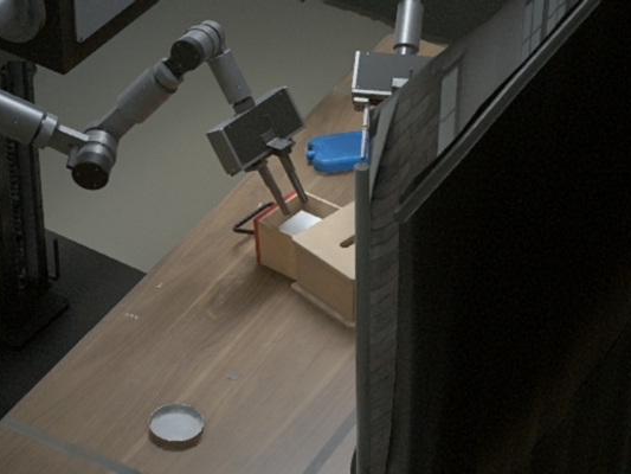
For this image, determine the depth of point (x=419, y=223). (Unit: feet) 11 feet.
Looking at this photo, what's the depth of the jar lid at (x=178, y=427)? (Unit: feet) 14 feet.
the depth at point (x=27, y=375)? (Unit: feet) 17 feet.
